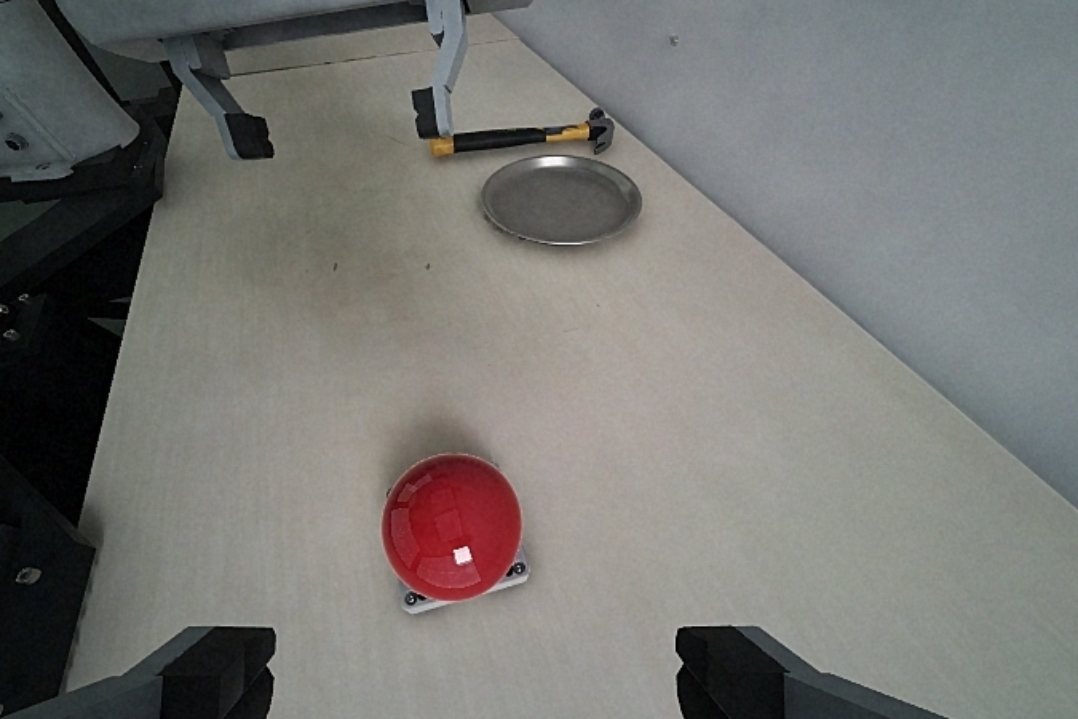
**Any idea how wide the red button is (cm)? Use a full sentence.**
The red button has a width of 8.5cm.

**So which is further, the silver metal plate or the red button? Use a full sentence.**
Of the silver metal plate and the red button, the one with the larger depth is the silver metal plate.

